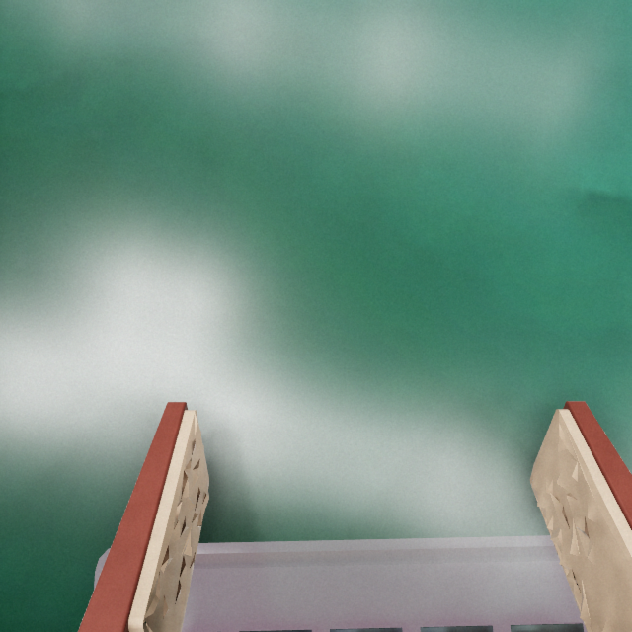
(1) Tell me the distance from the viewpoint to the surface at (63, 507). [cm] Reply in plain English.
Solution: The range from the camera to the surface at (63, 507) is 11 cm.
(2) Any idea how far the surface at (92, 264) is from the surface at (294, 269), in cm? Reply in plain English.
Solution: From the surface at (92, 264) to the surface at (294, 269) it is 5 cm.
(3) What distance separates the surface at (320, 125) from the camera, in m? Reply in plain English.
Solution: The surface at (320, 125) sits 0.13 m from the camera.
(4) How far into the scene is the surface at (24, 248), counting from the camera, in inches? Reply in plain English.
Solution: Relative to the camera, the surface at (24, 248) sits at a depth of 5 in.
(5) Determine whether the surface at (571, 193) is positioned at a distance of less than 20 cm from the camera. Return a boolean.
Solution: True
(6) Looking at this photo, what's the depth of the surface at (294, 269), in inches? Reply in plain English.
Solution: Along the camera's viewing axis, the surface at (294, 269) is 5 in out.
